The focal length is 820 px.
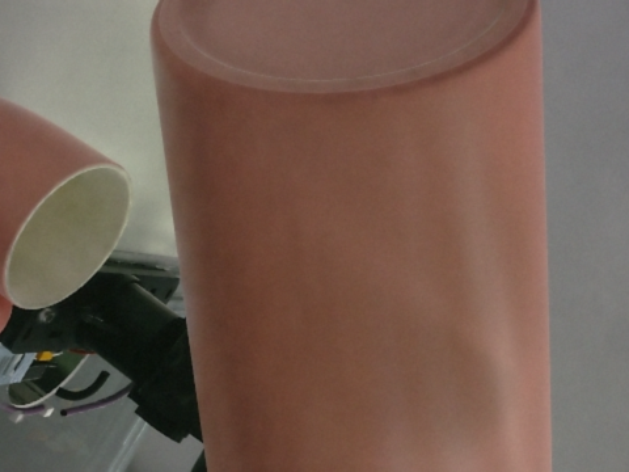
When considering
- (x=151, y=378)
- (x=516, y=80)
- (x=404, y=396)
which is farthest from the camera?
(x=151, y=378)

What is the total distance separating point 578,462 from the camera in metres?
0.86

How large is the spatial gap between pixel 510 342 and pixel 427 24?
0.189ft

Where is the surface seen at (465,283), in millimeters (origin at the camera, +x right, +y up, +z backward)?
(24, -8, -129)

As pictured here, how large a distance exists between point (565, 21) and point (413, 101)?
0.86m

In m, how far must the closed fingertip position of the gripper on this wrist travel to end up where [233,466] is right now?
0.04

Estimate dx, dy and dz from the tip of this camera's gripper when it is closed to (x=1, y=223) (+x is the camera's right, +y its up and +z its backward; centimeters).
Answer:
(-14.6, 4.5, -21.9)

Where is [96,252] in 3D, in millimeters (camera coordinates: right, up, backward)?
(-115, -9, -438)

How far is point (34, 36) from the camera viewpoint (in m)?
0.46

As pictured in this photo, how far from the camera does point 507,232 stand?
0.13m

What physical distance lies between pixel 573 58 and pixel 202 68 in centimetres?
85.4

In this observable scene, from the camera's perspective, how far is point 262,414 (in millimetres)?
149

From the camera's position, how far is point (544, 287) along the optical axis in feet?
0.50

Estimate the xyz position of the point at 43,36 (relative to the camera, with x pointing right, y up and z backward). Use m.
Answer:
(-0.151, 0.112, -0.464)

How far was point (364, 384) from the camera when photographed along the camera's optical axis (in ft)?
0.45

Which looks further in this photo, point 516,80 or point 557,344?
point 557,344

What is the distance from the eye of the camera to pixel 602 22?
2.920ft

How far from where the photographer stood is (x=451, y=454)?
150 millimetres

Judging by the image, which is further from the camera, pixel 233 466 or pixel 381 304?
pixel 233 466

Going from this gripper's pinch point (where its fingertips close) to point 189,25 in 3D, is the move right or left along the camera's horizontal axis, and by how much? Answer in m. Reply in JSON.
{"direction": "left", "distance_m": 0.029}

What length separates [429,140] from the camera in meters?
0.11

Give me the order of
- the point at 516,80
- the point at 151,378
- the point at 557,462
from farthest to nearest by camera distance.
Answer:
the point at 557,462
the point at 151,378
the point at 516,80

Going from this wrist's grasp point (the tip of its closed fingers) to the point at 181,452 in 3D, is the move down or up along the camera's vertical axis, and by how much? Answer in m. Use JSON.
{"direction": "down", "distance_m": 0.219}

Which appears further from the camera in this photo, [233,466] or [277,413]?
[233,466]

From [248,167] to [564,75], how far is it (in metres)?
0.85
